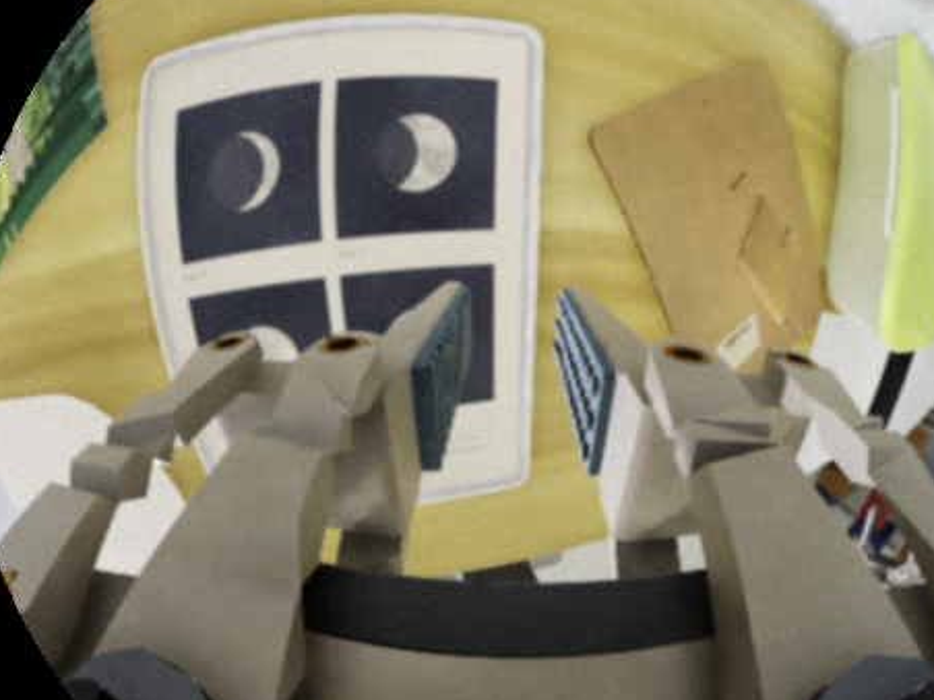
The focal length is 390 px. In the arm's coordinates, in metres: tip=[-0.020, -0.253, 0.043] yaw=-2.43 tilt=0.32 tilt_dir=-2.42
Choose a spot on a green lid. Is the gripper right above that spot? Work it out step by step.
Green lid: pixel (906, 304)
Going straight down, the gripper lands at: (469, 282)
Error right in the image ≈ 0.332 m
Error up in the image ≈ 0.008 m (measured in the arm's xy plane; from this camera angle, the point appears below the landing spot)
Image right, in the arm's axes = (cos(yaw), sin(yaw)) = (cos(-2.43), sin(-2.43)) = (-0.757, -0.653)
Image up, in the arm's axes = (-sin(yaw), cos(yaw)) = (0.653, -0.757)
Move = error right × image right + error up × image up = 0.332 × (-0.757, -0.653) + 0.008 × (0.653, -0.757) = (-0.246, -0.223) m
Goal = tip + move = (-0.020, -0.253) + (-0.246, -0.223) = (-0.266, -0.476) m
Distance to move = √((-0.246)² + (-0.223)²) = 0.332 m
Lined up (within 0.02 m)? 0.332 ≥ 0.02, so no
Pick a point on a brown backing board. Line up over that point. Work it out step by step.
Brown backing board: pixel (713, 137)
Going straight down, the gripper lands at: (469, 282)
Error right in the image ≈ 0.132 m
Error up in the image ≈ 0.083 m
Image right, in the arm's axes = (cos(yaw), sin(yaw)) = (cos(-2.43), sin(-2.43)) = (-0.757, -0.653)
Image up, in the arm's axes = (-sin(yaw), cos(yaw)) = (0.653, -0.757)
Move = error right × image right + error up × image up = 0.132 × (-0.757, -0.653) + 0.083 × (0.653, -0.757) = (-0.046, -0.149) m
Goal = tip + move = (-0.020, -0.253) + (-0.046, -0.149) = (-0.066, -0.402) m
Distance to move = √((-0.046)² + (-0.149)²) = 0.156 m
Lined up before moving (within 0.02 m)? 0.156 ≥ 0.02, so no
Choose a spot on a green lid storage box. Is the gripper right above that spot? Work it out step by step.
Green lid storage box: pixel (860, 242)
Going straight down, the gripper lands at: (469, 282)
Error right in the image ≈ 0.286 m
Error up in the image ≈ 0.045 m
Image right, in the arm's axes = (cos(yaw), sin(yaw)) = (cos(-2.43), sin(-2.43)) = (-0.757, -0.653)
Image up, in the arm's axes = (-sin(yaw), cos(yaw)) = (0.653, -0.757)
Move = error right × image right + error up × image up = 0.286 × (-0.757, -0.653) + 0.045 × (0.653, -0.757) = (-0.187, -0.221) m
Goal = tip + move = (-0.020, -0.253) + (-0.187, -0.221) = (-0.207, -0.474) m
Distance to move = √((-0.187)² + (-0.221)²) = 0.289 m
Lined up (within 0.02 m)? 0.289 ≥ 0.02, so no
